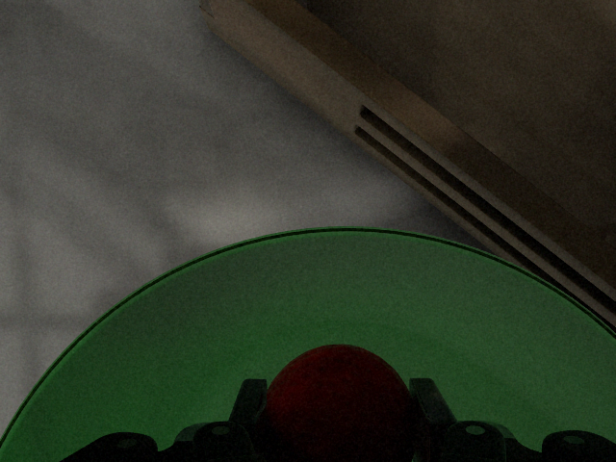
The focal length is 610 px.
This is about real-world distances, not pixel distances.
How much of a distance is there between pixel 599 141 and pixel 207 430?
0.515 feet

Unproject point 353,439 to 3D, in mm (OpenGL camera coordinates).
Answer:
(11, -49, -143)

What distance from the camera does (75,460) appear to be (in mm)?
116

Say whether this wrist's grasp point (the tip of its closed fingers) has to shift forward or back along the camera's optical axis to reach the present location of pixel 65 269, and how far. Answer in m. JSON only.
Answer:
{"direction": "forward", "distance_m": 0.028}

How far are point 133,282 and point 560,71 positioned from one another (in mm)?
160

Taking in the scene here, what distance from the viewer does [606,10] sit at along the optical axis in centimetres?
20.6

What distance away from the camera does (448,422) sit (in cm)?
13.8

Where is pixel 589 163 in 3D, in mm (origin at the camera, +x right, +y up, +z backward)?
(94, 23, -201)

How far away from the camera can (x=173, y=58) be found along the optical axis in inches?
8.24

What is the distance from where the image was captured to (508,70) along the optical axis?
20.4cm

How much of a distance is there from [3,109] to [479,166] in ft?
0.525

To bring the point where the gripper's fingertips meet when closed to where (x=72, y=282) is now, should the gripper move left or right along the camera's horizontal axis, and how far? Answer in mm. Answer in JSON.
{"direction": "left", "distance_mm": 87}

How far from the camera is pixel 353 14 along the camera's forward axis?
0.674ft

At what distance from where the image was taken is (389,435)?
147 mm

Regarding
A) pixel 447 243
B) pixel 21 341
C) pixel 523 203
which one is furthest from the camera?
pixel 21 341

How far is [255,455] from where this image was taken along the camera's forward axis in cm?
10.8

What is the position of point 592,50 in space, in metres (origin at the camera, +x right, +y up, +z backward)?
(0.096, 0.061, -0.205)

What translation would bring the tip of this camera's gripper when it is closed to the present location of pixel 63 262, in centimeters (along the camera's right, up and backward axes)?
(-9.0, 4.2, -2.8)

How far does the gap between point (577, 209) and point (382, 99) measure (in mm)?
88

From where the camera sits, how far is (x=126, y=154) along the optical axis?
0.678 feet

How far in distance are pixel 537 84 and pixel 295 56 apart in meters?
0.088

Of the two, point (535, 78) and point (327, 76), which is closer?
point (327, 76)

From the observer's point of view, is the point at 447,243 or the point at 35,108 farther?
the point at 35,108

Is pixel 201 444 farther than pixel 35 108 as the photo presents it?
No

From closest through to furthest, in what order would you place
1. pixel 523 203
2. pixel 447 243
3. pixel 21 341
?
pixel 447 243
pixel 523 203
pixel 21 341

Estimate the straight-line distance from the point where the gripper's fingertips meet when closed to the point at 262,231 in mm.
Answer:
64

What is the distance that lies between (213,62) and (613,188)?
5.57 inches
